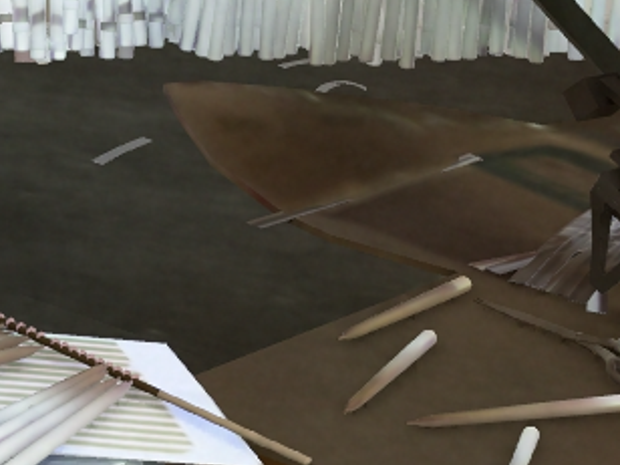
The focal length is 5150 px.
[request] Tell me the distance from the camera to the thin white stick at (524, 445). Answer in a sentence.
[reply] Looking through the camera, the thin white stick at (524, 445) is about 11.4 feet away.
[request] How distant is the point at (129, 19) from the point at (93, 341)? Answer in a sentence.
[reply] A straight line from the point at (93, 341) to the point at (129, 19) would be 2.1 feet long.
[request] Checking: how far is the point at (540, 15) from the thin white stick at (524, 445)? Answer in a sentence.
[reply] Between the point at (540, 15) and the thin white stick at (524, 445), the distance is 2.5 feet.
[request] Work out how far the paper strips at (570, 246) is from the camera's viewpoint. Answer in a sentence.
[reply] Along the camera's viewing axis, the paper strips at (570, 246) are 12.9 feet out.
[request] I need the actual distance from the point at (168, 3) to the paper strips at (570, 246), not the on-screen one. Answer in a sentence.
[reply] Between the point at (168, 3) and the paper strips at (570, 246), the distance is 1.3 feet.
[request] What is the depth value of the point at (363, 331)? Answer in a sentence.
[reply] The distance from the camera to the point at (363, 331) is 12.0 feet.
